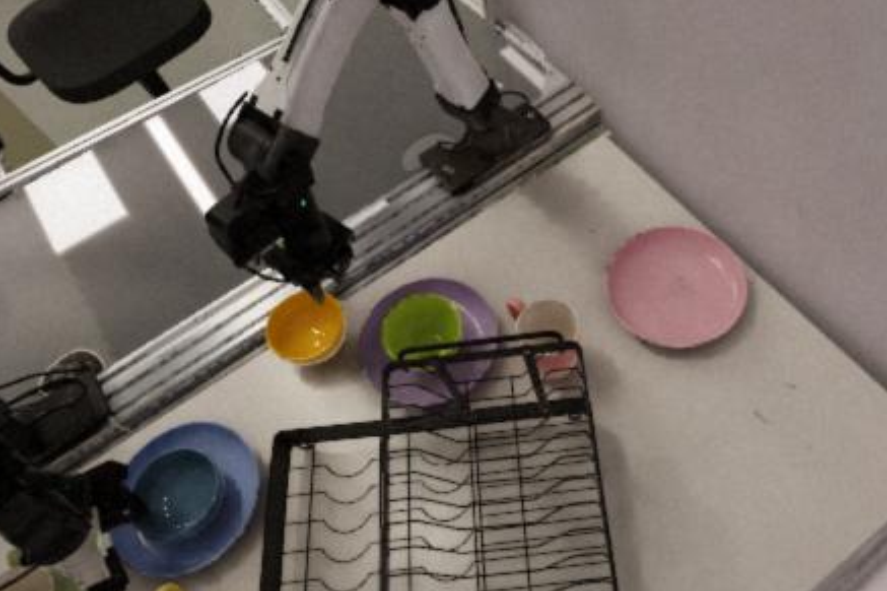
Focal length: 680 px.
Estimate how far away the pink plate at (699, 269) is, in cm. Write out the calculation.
True size ≈ 20.0 cm
Edge pixels: (604, 286), (746, 286)
Size in the image = 746 − 604 = 142 px
Depth = focal length × true size ÷ size in the image = 680 × 20.0 ÷ 142 = 95.8 cm
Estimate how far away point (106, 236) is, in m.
1.14
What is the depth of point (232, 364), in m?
1.02
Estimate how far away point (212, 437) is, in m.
0.94
